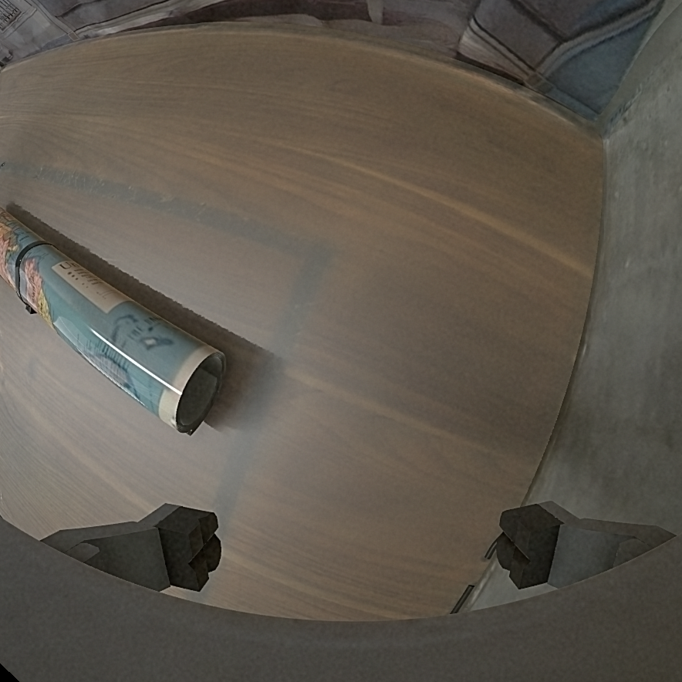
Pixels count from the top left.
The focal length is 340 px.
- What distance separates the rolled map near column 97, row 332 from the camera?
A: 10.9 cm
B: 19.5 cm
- B
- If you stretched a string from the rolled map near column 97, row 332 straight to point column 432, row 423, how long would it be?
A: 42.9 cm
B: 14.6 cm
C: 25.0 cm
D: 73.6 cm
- C
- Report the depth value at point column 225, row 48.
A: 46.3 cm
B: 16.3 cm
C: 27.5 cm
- C
